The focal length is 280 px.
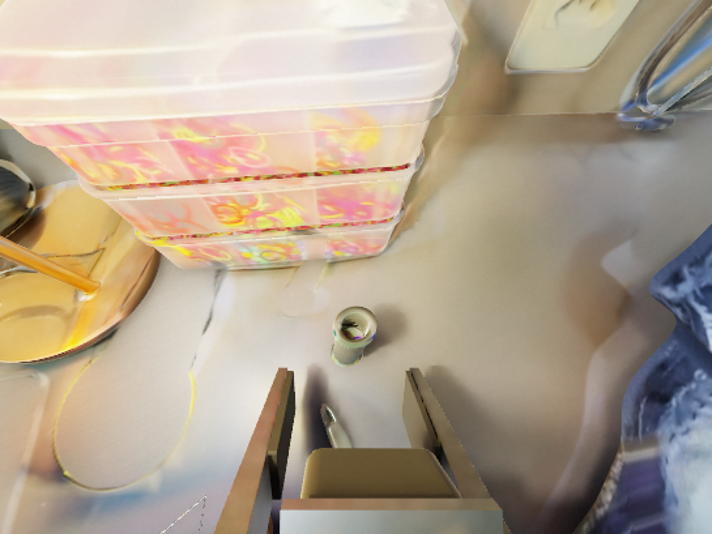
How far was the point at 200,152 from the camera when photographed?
10.7cm

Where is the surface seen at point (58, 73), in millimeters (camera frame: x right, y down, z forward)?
(-89, -57, 77)

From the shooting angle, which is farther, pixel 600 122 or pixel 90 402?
pixel 600 122

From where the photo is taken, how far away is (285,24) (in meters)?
0.095

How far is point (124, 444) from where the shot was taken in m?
0.138

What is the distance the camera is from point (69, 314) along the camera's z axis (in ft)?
0.510

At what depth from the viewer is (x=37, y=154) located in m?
0.220

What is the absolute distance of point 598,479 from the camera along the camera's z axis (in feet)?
0.508

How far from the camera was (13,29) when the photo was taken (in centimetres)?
8.5

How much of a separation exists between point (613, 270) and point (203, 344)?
28.5 centimetres

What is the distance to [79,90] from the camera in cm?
8.0

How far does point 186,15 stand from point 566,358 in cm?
25.3

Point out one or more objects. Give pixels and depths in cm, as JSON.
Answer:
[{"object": "cream wall socket", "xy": [585, 13], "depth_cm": 21.0}, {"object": "cables", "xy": [707, 4], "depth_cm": 20.9}, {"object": "small thread spool", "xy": [350, 337], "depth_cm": 14.5}]

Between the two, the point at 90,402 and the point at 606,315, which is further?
the point at 606,315

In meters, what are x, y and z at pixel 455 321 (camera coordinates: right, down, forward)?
(0.063, 0.037, 0.187)

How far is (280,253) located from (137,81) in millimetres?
113

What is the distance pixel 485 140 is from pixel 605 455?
241mm
